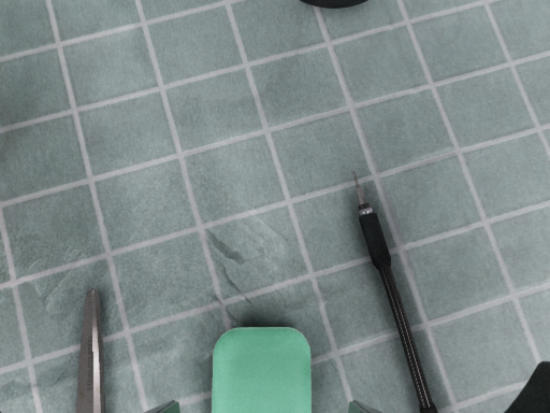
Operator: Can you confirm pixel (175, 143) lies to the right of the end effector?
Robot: no
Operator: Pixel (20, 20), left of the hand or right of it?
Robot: left
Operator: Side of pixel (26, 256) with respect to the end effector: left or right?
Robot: left
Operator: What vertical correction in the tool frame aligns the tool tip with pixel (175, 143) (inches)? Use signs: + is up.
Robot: +3.0
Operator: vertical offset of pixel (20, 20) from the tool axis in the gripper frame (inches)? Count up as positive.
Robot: +5.3
